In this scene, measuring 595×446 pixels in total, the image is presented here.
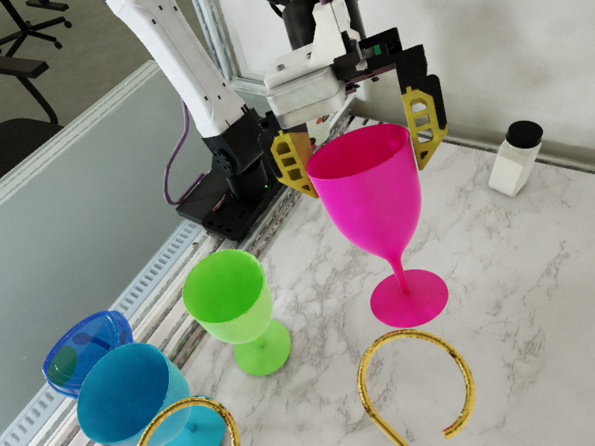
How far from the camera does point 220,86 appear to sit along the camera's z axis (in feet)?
1.701

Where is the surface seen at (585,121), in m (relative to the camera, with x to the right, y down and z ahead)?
(0.456, -0.160, 0.629)

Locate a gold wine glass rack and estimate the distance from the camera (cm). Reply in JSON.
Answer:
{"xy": [468, 375], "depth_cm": 17.5}

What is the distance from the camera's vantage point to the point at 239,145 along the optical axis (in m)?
0.541

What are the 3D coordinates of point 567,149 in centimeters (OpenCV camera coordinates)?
(46.2, -12.5, 67.8)

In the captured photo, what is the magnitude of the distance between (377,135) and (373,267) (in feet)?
0.880

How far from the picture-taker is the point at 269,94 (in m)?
0.233

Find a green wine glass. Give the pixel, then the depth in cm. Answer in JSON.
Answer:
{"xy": [240, 292], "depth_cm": 46.6}

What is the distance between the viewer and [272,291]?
22.35 inches

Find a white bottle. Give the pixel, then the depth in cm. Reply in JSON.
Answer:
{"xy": [512, 163], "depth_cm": 55.7}

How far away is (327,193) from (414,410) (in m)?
0.295

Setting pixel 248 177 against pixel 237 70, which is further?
pixel 237 70

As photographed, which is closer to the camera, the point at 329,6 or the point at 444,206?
the point at 329,6

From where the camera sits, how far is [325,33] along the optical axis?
214 millimetres

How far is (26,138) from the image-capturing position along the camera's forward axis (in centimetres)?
150.6

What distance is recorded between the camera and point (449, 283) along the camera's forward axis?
53.0cm

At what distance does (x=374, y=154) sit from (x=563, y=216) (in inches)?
15.01

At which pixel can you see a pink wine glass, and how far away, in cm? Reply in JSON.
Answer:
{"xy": [375, 197], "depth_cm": 28.5}

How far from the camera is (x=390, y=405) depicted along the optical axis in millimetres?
452

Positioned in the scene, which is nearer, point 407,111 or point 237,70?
point 407,111

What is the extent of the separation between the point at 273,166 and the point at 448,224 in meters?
0.366
